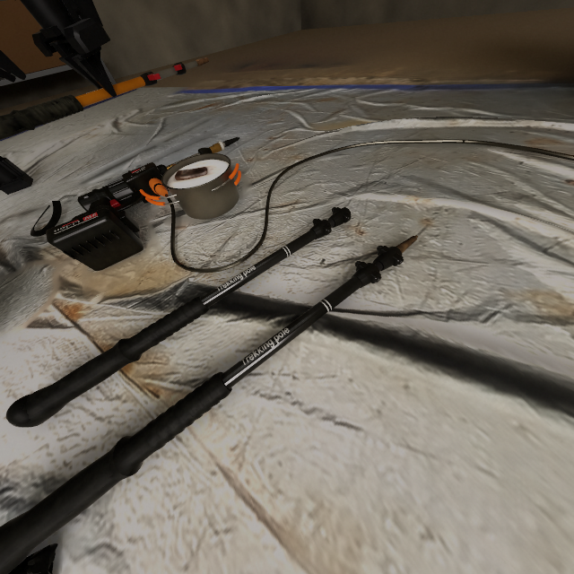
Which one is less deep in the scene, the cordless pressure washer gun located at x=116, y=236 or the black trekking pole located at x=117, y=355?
The black trekking pole.

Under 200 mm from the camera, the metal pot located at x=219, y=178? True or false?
False.

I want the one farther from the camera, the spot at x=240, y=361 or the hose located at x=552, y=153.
The hose located at x=552, y=153.

